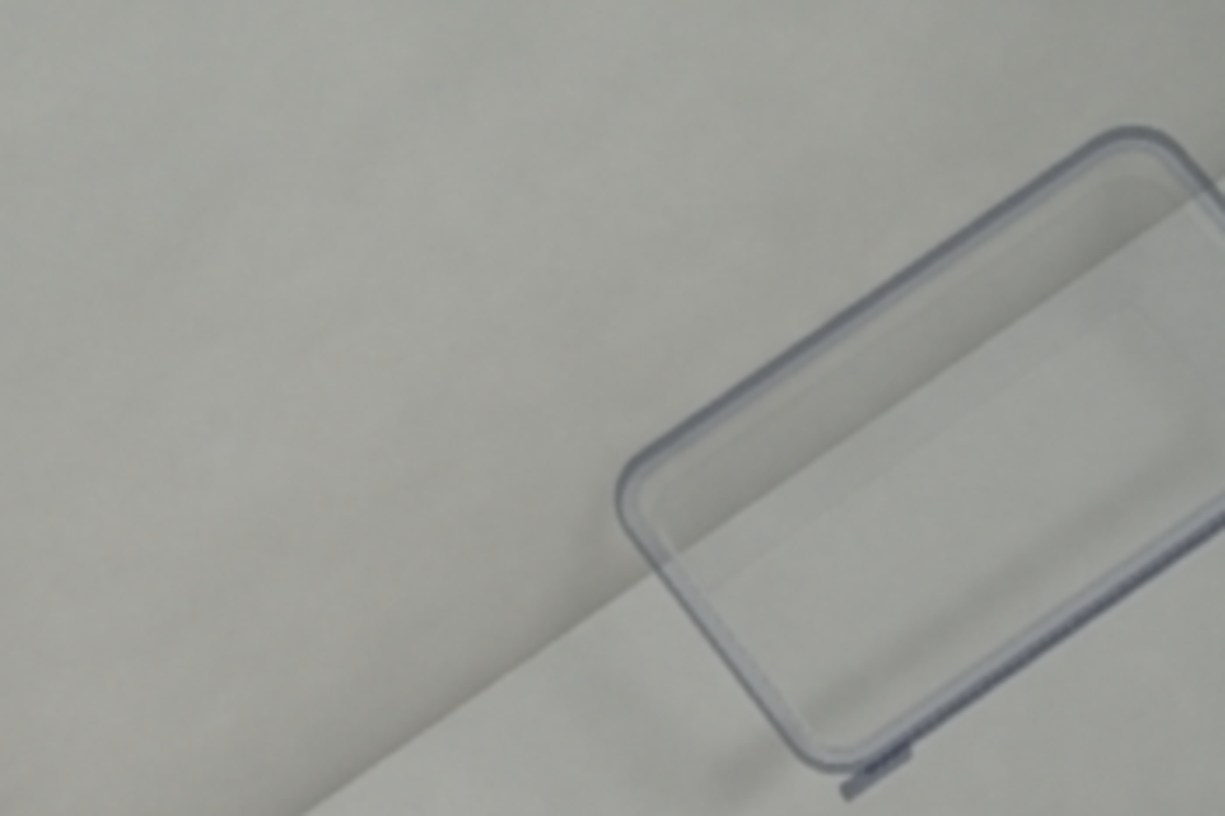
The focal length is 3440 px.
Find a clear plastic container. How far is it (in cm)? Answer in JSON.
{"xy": [1093, 358], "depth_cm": 94.1}
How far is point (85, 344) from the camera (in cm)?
76.3
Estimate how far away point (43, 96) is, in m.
0.684
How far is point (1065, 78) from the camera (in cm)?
92.4
